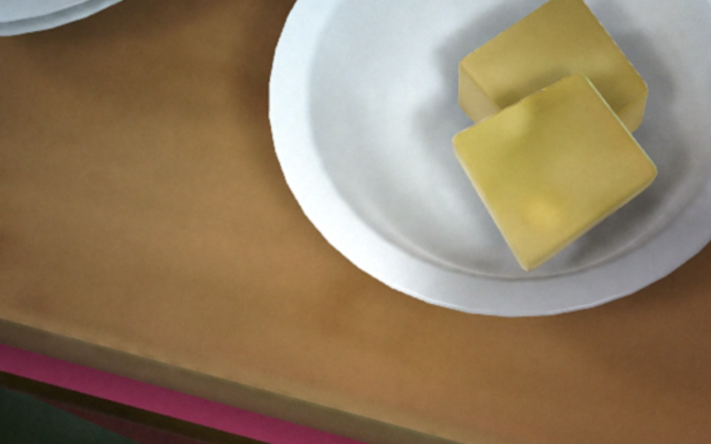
Where along the depth axis is the potato cube at pixel (539, 141), counting from the camera? -> 49.6 cm
Depth reading at the surface at (410, 284)? -> 48.9 cm
At what distance from the camera does the surface at (524, 410) appear? -> 51.3 cm
20 cm: is the surface at (320, 405) farther than that from the camera? Return a boolean. -> true
Please compute the straight-line distance between the surface at (196, 134) and the potato cube at pixel (539, 141). -> 8.4 cm
please estimate depth for the surface at (196, 134) -> 54.6 cm
